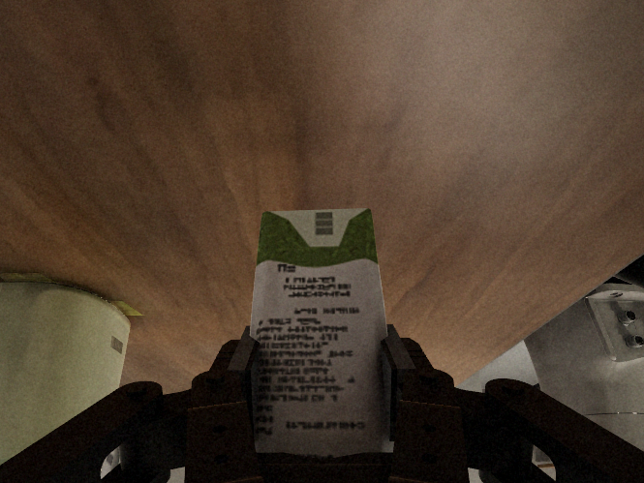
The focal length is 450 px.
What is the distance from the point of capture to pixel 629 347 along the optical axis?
1.765ft

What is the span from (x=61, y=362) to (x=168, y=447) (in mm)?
276

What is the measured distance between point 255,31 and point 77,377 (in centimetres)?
29.6

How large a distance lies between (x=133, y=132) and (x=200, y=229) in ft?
0.290

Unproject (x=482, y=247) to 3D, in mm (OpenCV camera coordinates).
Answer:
(107, 5, 309)

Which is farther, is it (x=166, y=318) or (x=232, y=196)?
(x=166, y=318)

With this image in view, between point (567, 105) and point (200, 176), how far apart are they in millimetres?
171

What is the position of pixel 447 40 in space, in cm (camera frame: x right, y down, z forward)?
(4.5, -7.2, 16.9)

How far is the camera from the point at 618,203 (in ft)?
0.873

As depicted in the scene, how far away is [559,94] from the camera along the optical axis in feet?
0.635

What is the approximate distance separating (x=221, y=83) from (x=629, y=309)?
581mm

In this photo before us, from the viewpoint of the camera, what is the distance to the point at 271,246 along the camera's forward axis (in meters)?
0.154

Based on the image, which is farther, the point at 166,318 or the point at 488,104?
the point at 166,318

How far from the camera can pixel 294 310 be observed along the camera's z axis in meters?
0.142

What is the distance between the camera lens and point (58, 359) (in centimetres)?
32.5

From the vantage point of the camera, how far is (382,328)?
0.467ft

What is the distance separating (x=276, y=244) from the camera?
154 millimetres

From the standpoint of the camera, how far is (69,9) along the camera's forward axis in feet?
0.501

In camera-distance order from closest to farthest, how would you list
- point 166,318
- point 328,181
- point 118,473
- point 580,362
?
point 118,473 < point 328,181 < point 166,318 < point 580,362

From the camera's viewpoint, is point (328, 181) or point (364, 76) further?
point (328, 181)

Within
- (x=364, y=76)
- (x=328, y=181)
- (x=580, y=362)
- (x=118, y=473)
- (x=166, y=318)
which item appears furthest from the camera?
(x=580, y=362)

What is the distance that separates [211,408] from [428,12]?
0.472ft

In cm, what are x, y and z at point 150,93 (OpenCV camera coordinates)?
(-7.1, -6.0, 18.5)
